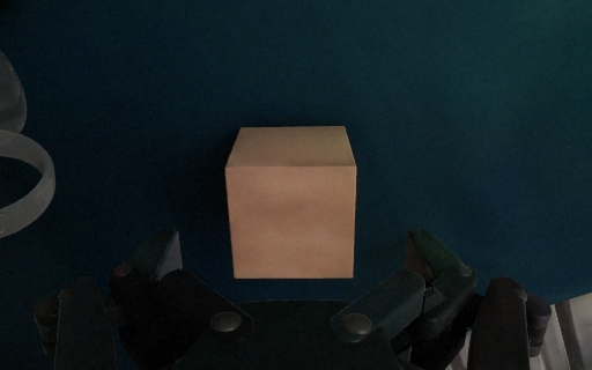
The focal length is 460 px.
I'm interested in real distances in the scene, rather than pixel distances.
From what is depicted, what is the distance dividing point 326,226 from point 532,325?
9.7cm

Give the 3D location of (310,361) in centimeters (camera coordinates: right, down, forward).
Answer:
(0.3, 4.0, 10.3)

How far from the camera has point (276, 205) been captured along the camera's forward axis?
0.694ft

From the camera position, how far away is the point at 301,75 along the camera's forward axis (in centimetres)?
24.8

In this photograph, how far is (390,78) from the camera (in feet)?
0.815

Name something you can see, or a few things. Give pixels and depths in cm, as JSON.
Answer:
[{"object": "light wooden block", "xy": [287, 227], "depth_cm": 21.6}]

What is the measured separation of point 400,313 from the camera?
121mm

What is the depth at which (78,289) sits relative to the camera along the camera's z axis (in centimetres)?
14.4

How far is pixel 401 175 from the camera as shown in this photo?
272mm

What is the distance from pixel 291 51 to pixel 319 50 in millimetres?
15

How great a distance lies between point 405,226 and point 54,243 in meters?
0.222

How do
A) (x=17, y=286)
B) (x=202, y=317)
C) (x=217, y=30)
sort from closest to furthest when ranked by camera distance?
(x=202, y=317) < (x=217, y=30) < (x=17, y=286)

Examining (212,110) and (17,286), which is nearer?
(212,110)

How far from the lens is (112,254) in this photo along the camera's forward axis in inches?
11.65

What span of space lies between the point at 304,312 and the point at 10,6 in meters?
0.225

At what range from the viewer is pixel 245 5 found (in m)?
0.234

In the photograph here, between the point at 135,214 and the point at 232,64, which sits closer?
the point at 232,64

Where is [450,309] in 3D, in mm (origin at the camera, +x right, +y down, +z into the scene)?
(46, 37, 137)
